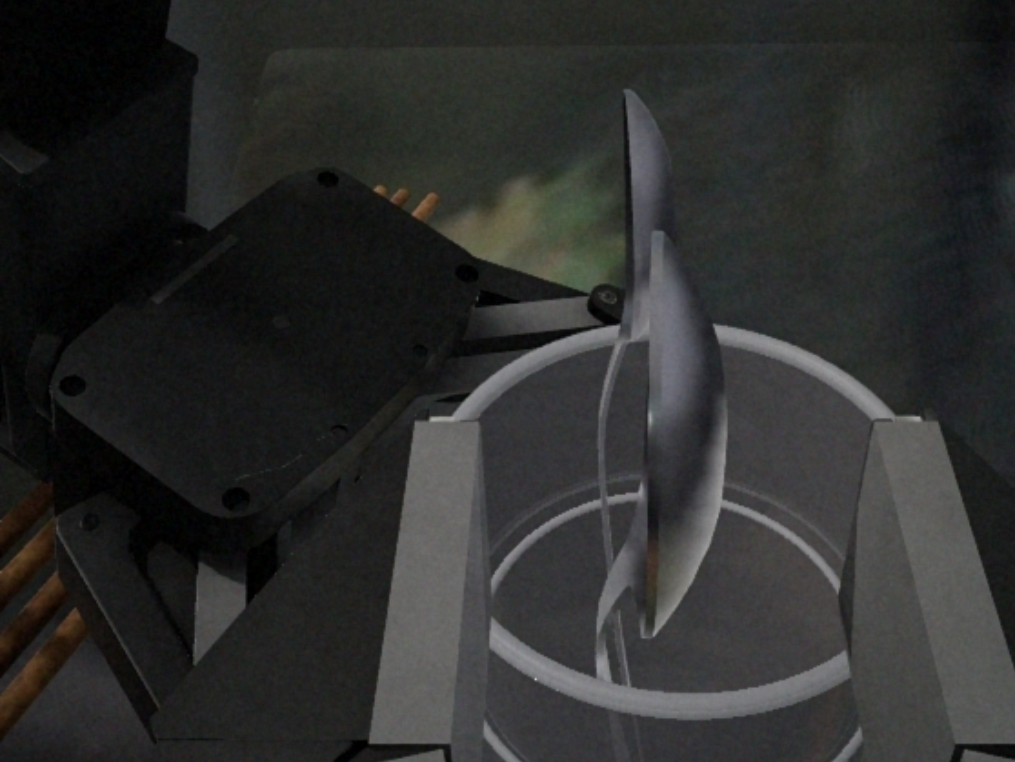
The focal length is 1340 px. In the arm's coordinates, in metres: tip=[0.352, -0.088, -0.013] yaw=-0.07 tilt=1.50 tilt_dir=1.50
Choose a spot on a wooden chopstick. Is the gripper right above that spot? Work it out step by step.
Wooden chopstick: at (19, 702)
Spot straight below the gripper: (664, 603)
Offset right in the picture ≈ -0.137 m
Offset up in the picture ≈ 0.082 m (measured in the arm's xy plane; from this camera angle, the point appears below the landing spot)
Picture right, in the arm's axes = (cos(yaw), sin(yaw)) = (cos(-0.07), sin(-0.07)) = (0.998, -0.070)
Picture up, in the arm's axes = (-sin(yaw), cos(yaw)) = (0.070, 0.998)
Move = offset right · picture right + offset up · picture up = -0.137 · (0.998, -0.070) + 0.082 · (0.070, 0.998) = (-0.131, 0.091) m
Target = tip + move = (0.352, -0.088) + (-0.131, 0.091) = (0.221, 0.003) m
Length of the move = √((-0.131)² + 0.091²) = 0.160 m
Lined up (within 0.02 m)? 0.160 ≥ 0.02, so no
